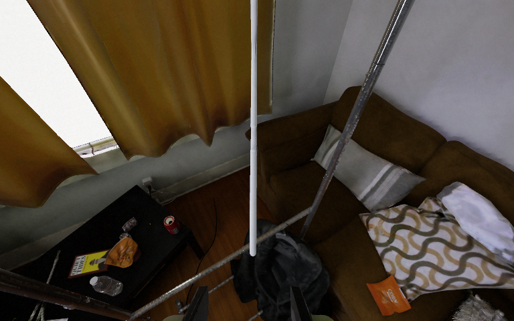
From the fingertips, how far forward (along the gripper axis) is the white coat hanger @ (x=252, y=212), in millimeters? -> ~46mm
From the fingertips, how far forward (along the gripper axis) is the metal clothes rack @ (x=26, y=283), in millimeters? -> ~182mm
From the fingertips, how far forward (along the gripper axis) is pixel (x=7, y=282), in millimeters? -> ~157mm
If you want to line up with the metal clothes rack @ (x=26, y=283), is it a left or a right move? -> left
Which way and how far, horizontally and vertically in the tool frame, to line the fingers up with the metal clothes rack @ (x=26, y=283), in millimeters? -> 364mm left / 93mm down
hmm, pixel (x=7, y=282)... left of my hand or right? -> left
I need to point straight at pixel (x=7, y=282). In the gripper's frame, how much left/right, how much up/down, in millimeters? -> 364mm left / 77mm down
